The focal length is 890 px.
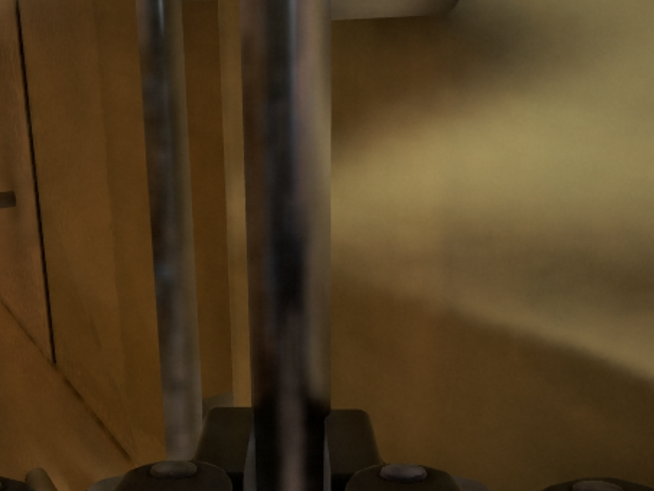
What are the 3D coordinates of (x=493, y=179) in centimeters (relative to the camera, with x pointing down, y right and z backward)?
(-0.9, 2.3, -12.5)

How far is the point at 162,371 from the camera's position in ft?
0.843

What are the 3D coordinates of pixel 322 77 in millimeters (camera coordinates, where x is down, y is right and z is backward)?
(-22, -1, -114)

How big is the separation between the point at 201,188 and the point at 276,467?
17.0 cm

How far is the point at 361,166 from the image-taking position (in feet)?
0.498

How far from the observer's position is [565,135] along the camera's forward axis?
11.3 cm

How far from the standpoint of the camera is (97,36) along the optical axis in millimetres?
349

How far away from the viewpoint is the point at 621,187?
0.107 meters

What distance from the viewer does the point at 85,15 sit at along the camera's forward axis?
357 mm

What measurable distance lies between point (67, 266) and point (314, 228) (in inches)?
13.84

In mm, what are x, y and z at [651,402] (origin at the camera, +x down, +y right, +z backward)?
(19, 39, -108)

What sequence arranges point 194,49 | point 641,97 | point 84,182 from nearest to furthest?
point 641,97, point 194,49, point 84,182

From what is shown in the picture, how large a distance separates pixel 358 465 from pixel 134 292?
0.271m

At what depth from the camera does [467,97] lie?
0.415 ft

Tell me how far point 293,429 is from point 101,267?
28.6cm

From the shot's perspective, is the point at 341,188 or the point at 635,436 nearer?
the point at 635,436

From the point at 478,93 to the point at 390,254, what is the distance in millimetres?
35

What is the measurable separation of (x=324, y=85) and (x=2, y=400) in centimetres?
62.4

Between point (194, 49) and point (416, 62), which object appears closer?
point (416, 62)

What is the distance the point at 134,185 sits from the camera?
0.341 m

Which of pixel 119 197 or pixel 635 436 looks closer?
pixel 635 436

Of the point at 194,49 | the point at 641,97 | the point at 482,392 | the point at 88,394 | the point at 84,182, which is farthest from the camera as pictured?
the point at 88,394

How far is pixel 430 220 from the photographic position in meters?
0.138
